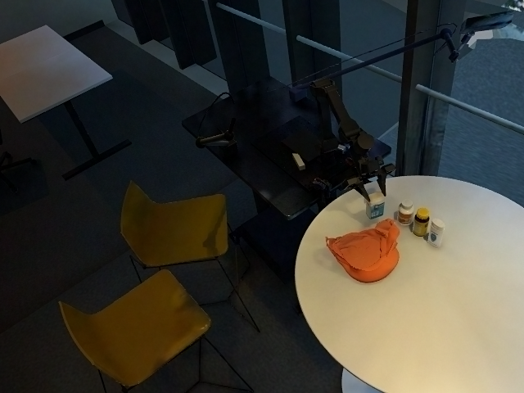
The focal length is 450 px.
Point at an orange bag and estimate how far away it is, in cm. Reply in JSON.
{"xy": [371, 256], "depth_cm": 158.1}
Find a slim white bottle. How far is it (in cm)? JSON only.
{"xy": [435, 243], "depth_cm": 155.4}
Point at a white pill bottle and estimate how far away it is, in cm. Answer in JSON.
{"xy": [404, 216], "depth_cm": 162.2}
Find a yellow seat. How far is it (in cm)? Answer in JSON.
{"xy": [143, 320], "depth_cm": 193.8}
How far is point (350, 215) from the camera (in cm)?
172.6
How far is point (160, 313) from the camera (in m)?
1.952
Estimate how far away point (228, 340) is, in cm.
260.0
